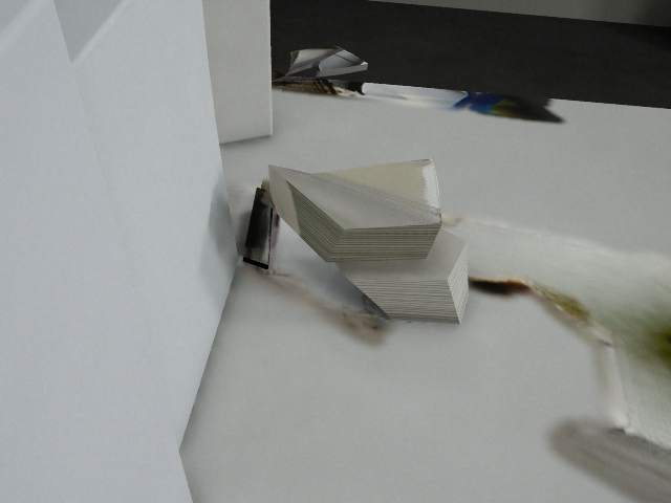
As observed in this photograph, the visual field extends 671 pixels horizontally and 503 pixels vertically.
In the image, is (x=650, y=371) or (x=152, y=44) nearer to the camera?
(x=152, y=44)

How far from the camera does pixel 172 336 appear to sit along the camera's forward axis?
36.9 cm

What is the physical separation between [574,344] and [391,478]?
0.157 m

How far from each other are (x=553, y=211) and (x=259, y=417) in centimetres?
29.8

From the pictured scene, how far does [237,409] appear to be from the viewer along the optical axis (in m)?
0.400

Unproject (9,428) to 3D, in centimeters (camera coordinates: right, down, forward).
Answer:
(-7.8, 4.2, 18.0)

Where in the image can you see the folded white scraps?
[308, 58]

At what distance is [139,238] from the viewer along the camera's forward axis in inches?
12.87

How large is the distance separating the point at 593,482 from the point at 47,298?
29.4cm

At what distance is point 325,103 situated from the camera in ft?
2.255

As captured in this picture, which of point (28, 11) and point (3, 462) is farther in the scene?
point (28, 11)

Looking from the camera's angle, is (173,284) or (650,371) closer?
(173,284)

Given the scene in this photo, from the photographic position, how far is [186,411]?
0.386 metres

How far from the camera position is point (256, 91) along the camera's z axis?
0.596m

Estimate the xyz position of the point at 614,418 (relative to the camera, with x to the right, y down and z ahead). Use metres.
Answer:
(0.155, 0.093, 0.415)

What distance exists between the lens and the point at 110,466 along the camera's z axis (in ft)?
0.804

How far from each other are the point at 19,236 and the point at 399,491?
0.797 feet

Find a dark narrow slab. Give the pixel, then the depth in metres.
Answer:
(256, 234), 0.514 metres

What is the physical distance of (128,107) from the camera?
307 millimetres
